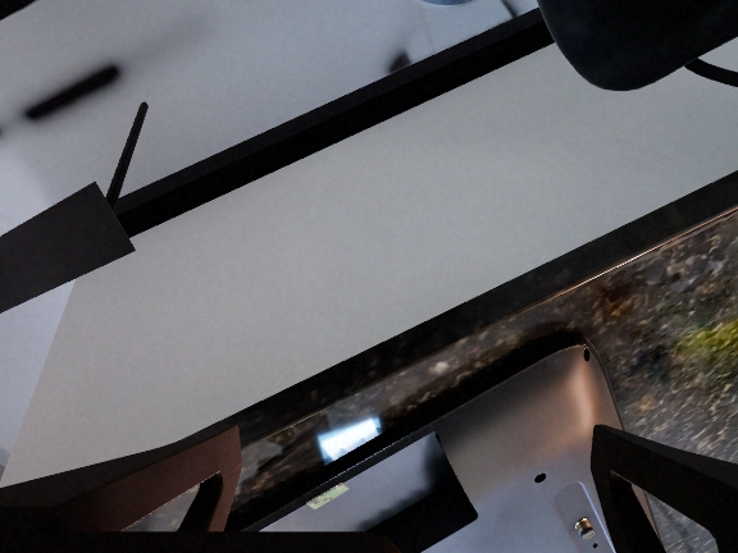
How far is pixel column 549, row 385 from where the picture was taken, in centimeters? 32.4 cm.
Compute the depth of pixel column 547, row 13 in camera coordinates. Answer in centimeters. 58.1 cm.
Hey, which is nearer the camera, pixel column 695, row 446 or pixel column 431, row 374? Pixel column 431, row 374.
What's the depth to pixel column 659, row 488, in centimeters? 11.1 cm.
